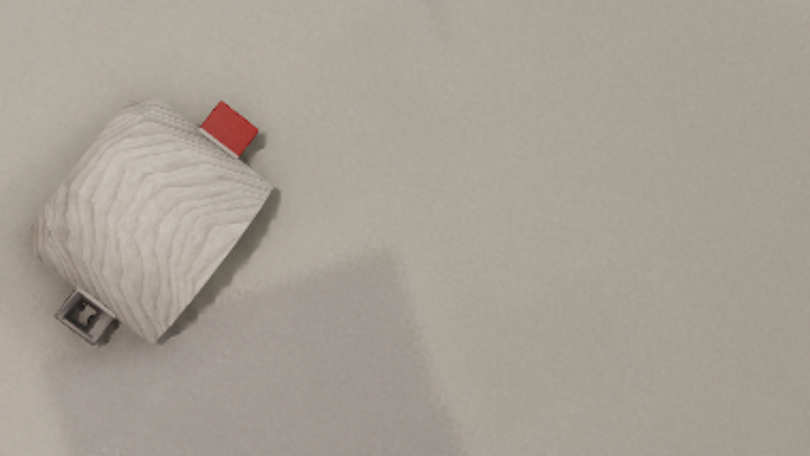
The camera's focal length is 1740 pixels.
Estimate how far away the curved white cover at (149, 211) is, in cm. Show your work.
Physical span ≈ 10.9 cm
Edge pixels: (63, 323), (230, 108)
Span in the image = √((230 − 63)² + (323 − 108)²) = 272 px
Depth = focal length × physical span ÷ span in the image = 1740 × 10.9 ÷ 272 = 69.7 cm
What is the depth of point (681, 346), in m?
0.769
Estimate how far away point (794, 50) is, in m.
0.800
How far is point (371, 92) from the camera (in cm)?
75.1
